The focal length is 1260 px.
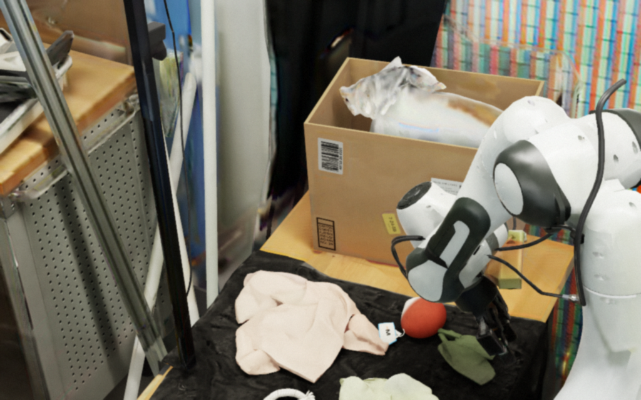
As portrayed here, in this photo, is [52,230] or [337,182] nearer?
[337,182]

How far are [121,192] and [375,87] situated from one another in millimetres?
933

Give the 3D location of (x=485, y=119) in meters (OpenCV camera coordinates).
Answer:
(0.308, -0.150, 2.352)

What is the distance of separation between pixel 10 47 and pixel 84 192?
0.415m

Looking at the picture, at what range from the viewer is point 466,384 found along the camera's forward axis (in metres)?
2.233

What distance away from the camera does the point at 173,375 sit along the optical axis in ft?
7.457

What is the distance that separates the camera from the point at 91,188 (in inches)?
109.33

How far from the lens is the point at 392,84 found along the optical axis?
2.366 meters

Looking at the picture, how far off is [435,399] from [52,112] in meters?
1.064

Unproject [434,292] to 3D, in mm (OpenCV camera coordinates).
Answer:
(172, 140, 1898)

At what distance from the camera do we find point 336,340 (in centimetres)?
229.4

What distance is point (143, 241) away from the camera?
324.0 centimetres

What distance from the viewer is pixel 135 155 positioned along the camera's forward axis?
3091 mm

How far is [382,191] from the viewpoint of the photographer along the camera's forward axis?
2.404 m

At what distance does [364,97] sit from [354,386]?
57.9cm

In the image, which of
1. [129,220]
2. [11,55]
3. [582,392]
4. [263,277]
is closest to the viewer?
[582,392]

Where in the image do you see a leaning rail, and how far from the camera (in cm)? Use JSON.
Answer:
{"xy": [153, 344], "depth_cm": 305.7}

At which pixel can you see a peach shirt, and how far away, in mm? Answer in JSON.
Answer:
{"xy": [285, 302], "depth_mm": 2371}

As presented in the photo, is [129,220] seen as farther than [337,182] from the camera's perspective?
Yes
